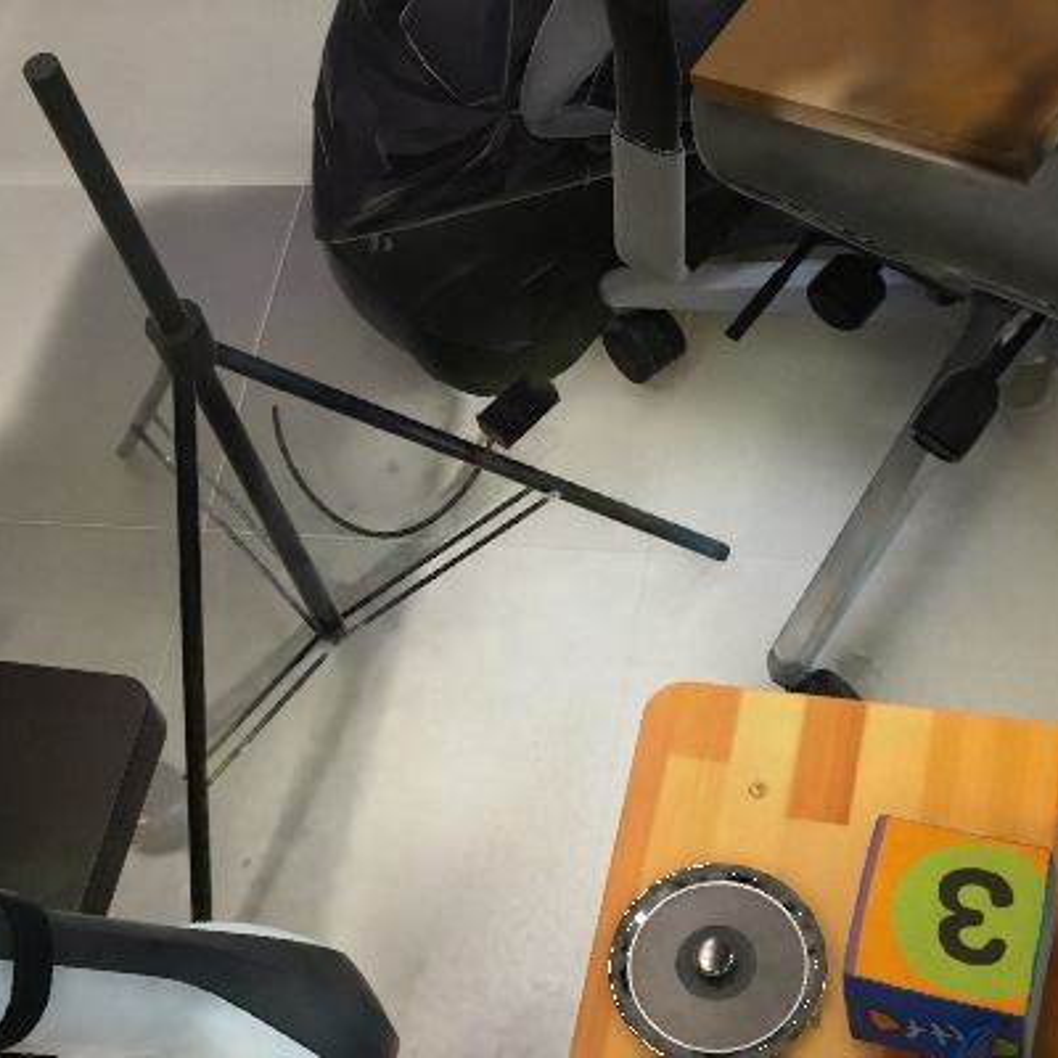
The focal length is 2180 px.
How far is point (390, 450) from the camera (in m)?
1.92
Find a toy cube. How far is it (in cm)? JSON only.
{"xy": [982, 942], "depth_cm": 89.0}
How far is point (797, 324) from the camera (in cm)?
189.3
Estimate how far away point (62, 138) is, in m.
1.29
